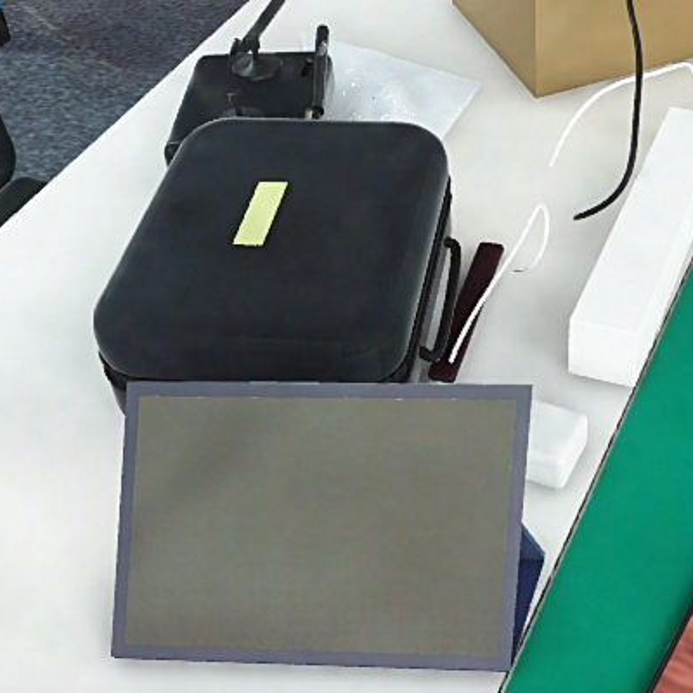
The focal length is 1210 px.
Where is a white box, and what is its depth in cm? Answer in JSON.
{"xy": [608, 345], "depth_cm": 79.0}
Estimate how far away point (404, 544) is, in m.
0.652
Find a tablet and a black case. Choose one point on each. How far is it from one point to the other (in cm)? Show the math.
Tablet: at (271, 525), depth ≈ 66.0 cm
Black case: at (356, 217), depth ≈ 81.2 cm
Difference across the image ≈ 18.9 cm
Depth difference = 81.2 - 66.0 = 15.2 cm
Distance = √(difference across the image² + depth difference²) = √(18.9² + 15.2²) = 24.3 cm
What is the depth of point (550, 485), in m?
0.746
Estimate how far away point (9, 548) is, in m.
0.746
